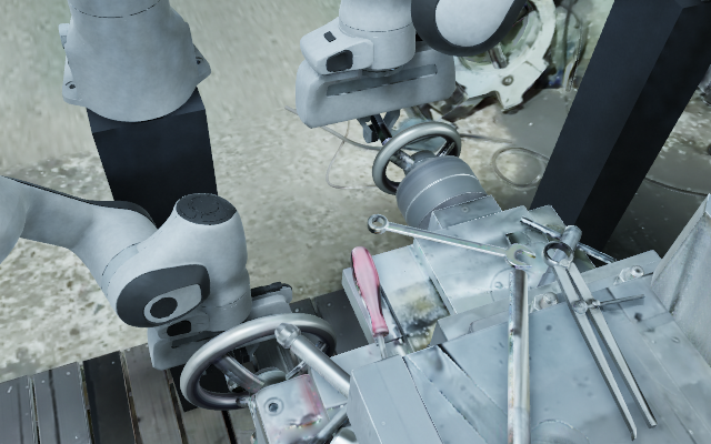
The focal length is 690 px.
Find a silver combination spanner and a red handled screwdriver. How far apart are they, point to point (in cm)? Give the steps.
Silver combination spanner: pixel (482, 248), depth ≈ 74.0 cm
Red handled screwdriver: pixel (366, 270), depth ≈ 71.2 cm
Difference across the image ≈ 12.7 cm
Depth difference = 74.0 − 71.2 = 2.8 cm
Total distance = √(difference across the image² + depth difference²) = √(12.7² + 2.8²) = 13.0 cm
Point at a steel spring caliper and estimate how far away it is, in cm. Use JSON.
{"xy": [578, 306], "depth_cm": 51.2}
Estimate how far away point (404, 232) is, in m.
0.748
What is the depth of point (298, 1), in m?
2.534
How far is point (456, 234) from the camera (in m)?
0.756
